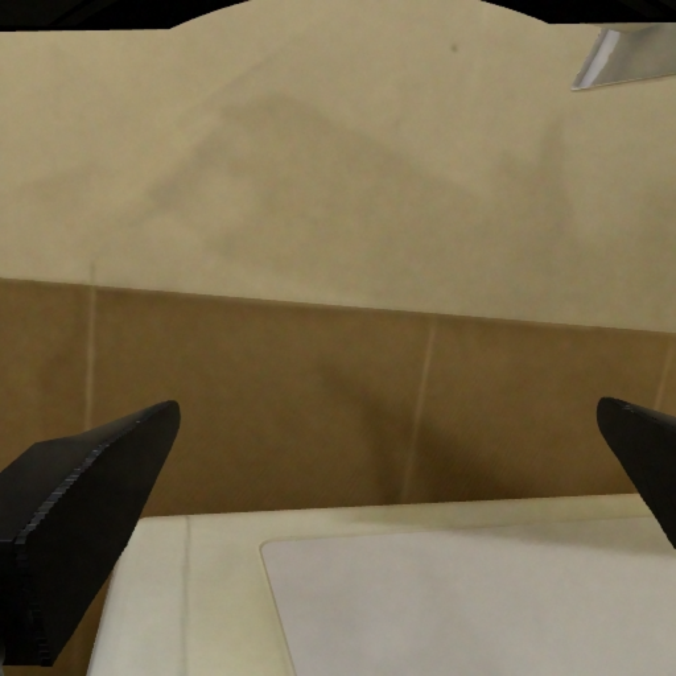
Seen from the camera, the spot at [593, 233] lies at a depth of 55.0 cm.
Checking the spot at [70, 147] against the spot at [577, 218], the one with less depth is the spot at [70, 147].
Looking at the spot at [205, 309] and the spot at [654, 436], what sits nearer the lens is the spot at [654, 436].
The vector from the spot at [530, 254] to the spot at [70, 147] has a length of 41.2 cm.
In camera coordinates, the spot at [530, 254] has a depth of 53.5 cm.
